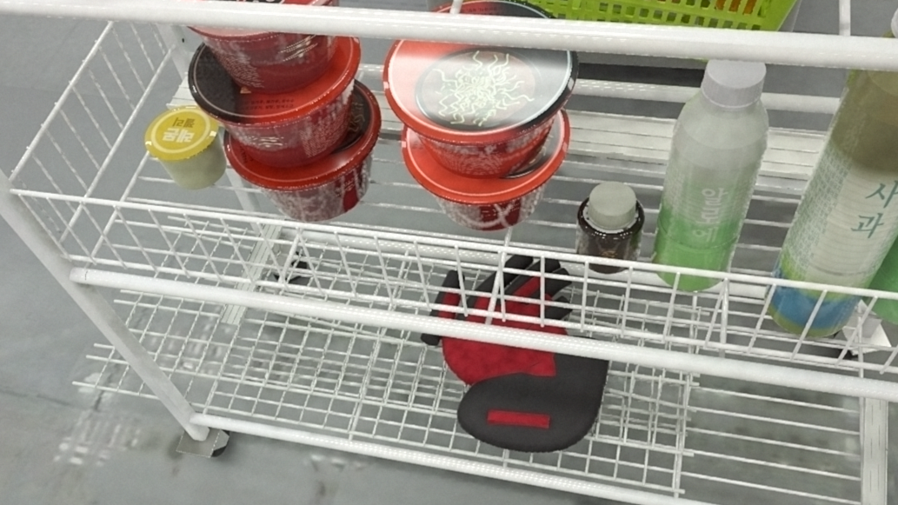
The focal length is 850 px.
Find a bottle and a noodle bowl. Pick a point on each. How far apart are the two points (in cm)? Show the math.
Bottle: at (708, 164), depth ≈ 48.4 cm
Noodle bowl: at (308, 189), depth ≈ 60.8 cm
Gap in the image plane ≈ 24.6 cm
Depth gap = 60.8 - 48.4 = 12.4 cm
Straight-line distance = √(gap in the image plane² + depth gap²) = √(24.6² + 12.4²) = 27.5 cm
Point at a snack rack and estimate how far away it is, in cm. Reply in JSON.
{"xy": [210, 439], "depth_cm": 93.8}
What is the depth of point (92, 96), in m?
1.369
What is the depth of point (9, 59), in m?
1.449
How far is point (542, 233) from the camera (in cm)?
110.7
